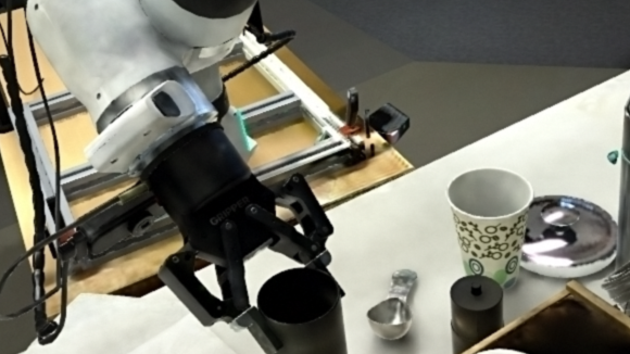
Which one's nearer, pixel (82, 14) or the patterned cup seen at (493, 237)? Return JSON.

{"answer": "pixel (82, 14)"}

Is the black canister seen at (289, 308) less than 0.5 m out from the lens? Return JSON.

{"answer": false}

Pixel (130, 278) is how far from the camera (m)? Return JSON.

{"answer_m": 1.220}

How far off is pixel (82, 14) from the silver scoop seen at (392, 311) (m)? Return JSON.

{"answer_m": 0.453}

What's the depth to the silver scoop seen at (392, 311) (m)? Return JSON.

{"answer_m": 0.892}

